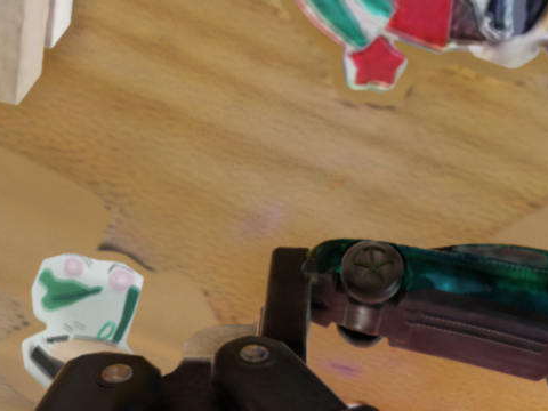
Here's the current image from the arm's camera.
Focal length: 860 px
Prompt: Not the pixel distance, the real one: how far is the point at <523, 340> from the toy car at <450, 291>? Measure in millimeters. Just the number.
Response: 16

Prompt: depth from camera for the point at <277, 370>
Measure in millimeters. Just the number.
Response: 115

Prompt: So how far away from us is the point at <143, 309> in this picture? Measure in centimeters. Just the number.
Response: 24.7

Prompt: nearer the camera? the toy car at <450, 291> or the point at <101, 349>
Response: toy car at <450, 291>

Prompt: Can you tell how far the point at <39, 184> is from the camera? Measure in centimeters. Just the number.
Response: 22.6

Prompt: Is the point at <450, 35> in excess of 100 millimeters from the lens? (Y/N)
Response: Y

